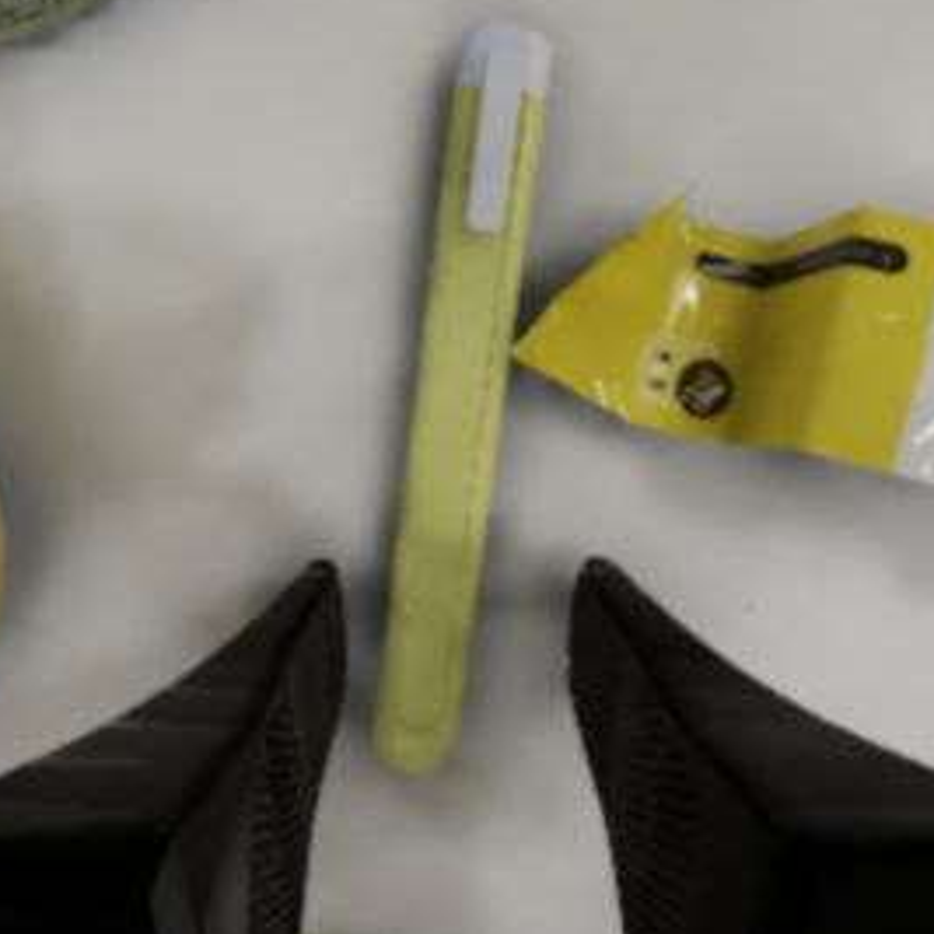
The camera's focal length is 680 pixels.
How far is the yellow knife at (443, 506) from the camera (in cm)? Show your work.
Physical span ≈ 12.2 cm
Opposite edges: (408, 769), (510, 21)
Span in pixels = √((510 − 408)² + (769 − 21)²) = 755 px
Depth = focal length × physical span / span in pixels = 680 × 12.2 / 755 = 11.0 cm
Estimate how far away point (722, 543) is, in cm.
12.5
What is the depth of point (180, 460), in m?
0.120
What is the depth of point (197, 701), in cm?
7.1
